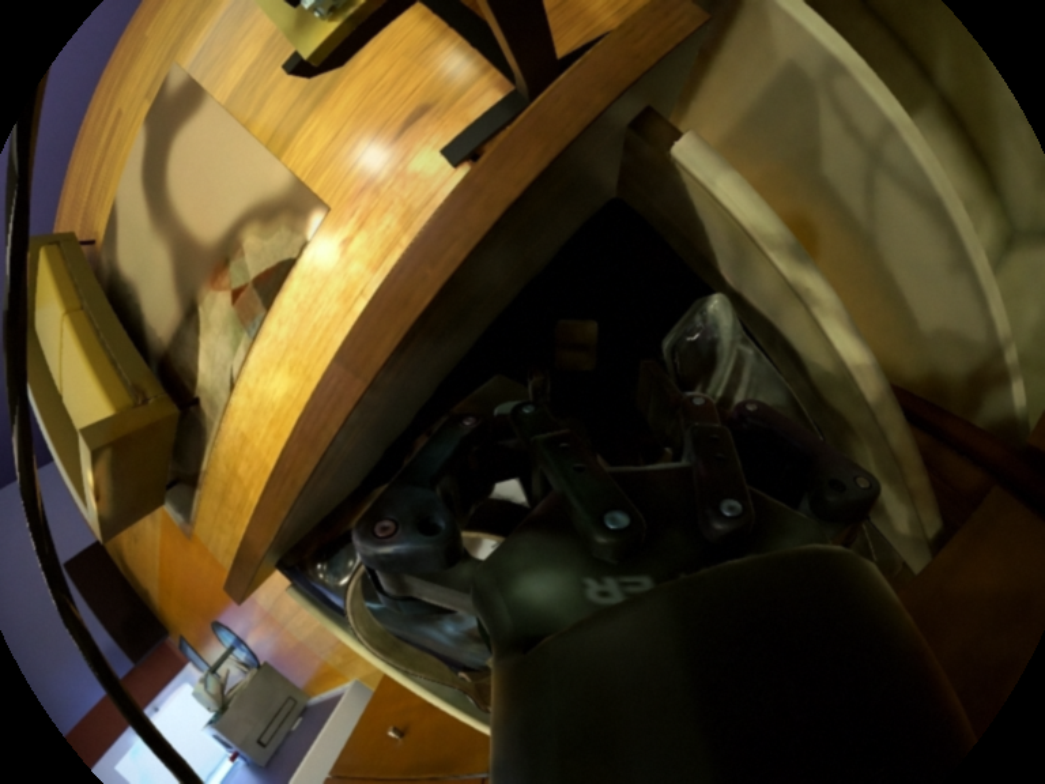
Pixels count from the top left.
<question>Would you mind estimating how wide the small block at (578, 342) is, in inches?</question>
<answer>roughly 0.9 in</answer>
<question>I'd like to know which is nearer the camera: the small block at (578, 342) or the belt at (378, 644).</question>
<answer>the belt</answer>
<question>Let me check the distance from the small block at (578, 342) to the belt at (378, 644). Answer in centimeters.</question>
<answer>roughly 17.9 cm</answer>
